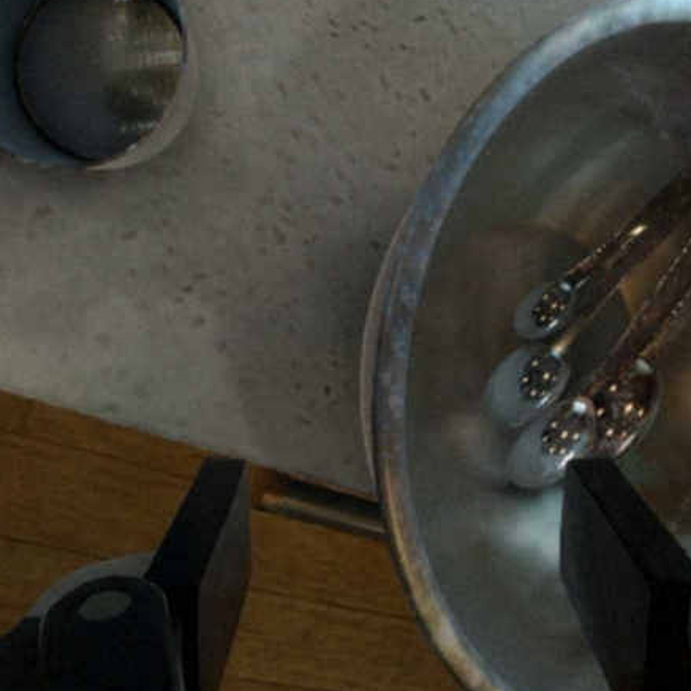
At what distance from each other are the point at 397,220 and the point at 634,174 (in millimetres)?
85

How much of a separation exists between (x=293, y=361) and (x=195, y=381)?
29mm

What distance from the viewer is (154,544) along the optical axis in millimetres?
1118

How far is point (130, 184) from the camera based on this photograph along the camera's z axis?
7.87 inches

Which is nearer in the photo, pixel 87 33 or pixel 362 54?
pixel 87 33

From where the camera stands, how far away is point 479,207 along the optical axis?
0.238 meters

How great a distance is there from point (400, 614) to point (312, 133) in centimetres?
120.1

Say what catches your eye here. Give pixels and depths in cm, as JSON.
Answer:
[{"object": "metal utensil", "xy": [33, 48], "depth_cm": 18.6}]

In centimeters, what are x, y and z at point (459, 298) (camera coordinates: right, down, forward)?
(3.7, -1.6, 24.4)

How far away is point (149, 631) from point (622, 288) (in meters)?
0.238

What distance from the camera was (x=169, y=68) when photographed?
0.612ft

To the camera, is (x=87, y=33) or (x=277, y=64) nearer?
(x=87, y=33)

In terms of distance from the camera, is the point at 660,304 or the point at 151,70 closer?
the point at 151,70

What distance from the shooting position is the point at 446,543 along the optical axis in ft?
0.738

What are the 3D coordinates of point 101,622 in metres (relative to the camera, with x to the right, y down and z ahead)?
(-0.023, 0.026, 0.072)

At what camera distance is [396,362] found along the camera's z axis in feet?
0.484

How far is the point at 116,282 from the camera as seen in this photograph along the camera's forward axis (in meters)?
0.200

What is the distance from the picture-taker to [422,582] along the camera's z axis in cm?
15.2
